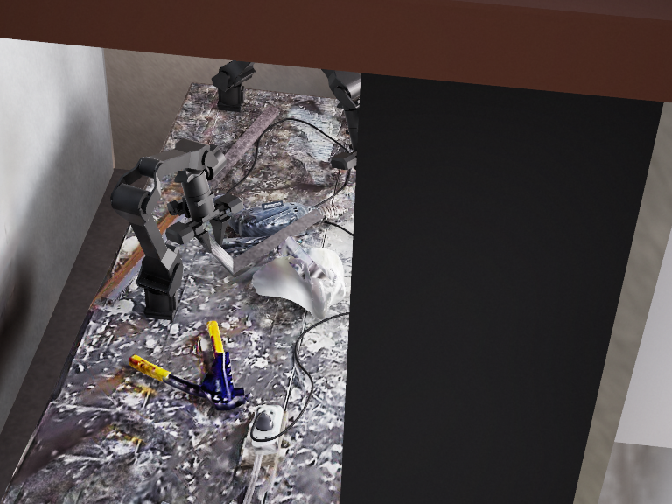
[request] In this image, is the white plastic bag at (x=317, y=300) over 600 centimeters away from the camera?
[reply] no
[request] What's the depth to the spot at pixel (x=112, y=283)? No need to be exact.
[reply] approximately 300 centimeters
[request] What depth would a depth sensor at the camera report for the flat metal strip at (x=228, y=262)? No need to be exact.
[reply] approximately 299 centimeters
[request] Now find how far the flat metal strip at (x=228, y=262) is from the white plastic bag at (x=317, y=300). No need to be exact.
[reply] approximately 24 centimeters
